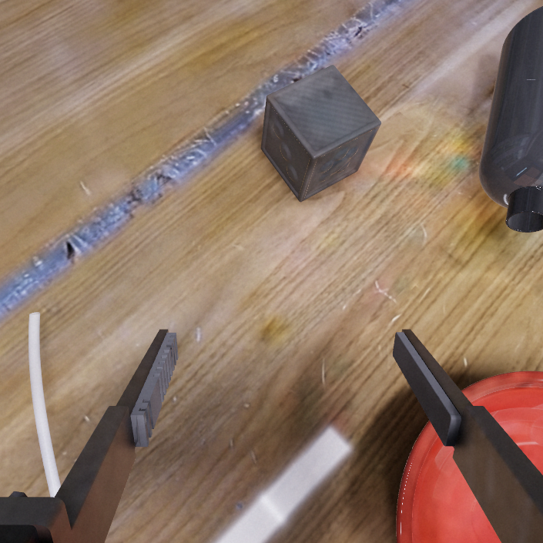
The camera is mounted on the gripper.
sideways + vertical offset from gripper axis to the dark grey block located at (318, 141)
(Unit: centimeters) A rough figure will do. Don't use digits.
Answer: Right by three centimetres / up by seven centimetres.
Quick check: the surface at (233, 370) or the surface at (49, 189), which is closer to the claw?
Answer: The surface at (233, 370).
Along the gripper's axis, how far is the dark grey block located at (318, 141) ahead of the jaws, in centimeters? A rough figure will do. Don't use digits.
Answer: Twelve centimetres.
